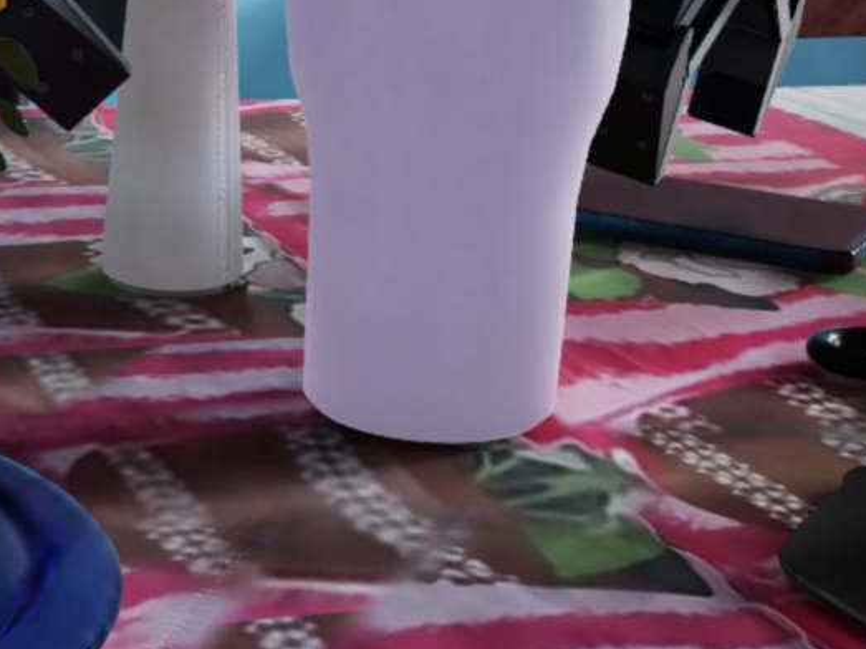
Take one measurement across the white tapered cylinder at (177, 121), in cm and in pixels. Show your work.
Actual size: about 3.9 cm
Endpoints: (114, 121), (240, 121)
Size in the image = 240 - 114 = 126 px
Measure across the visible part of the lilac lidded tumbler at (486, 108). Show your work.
Actual size: about 7.6 cm
Endpoints: (299, 101), (602, 113)
Size in the image = sqrt((602 - 299)^2 + (113 - 101)^2) = 303 px
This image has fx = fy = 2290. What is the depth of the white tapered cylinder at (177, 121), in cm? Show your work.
Distance from the camera = focal length * actual size / size in the image = 2290 * 3.9 / 126 = 70.9 cm
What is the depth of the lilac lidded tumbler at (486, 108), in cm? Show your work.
Distance from the camera = focal length * actual size / size in the image = 2290 * 7.6 / 303 = 57.4 cm
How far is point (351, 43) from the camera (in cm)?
56.0
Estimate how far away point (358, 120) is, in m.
0.568
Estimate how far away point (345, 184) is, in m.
0.581
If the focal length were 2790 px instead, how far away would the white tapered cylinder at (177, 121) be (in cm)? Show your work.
Distance from the camera = focal length * actual size / size in the image = 2790 * 3.9 / 126 = 86.4 cm
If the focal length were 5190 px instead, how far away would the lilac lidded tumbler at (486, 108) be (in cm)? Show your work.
Distance from the camera = focal length * actual size / size in the image = 5190 * 7.6 / 303 = 130.2 cm
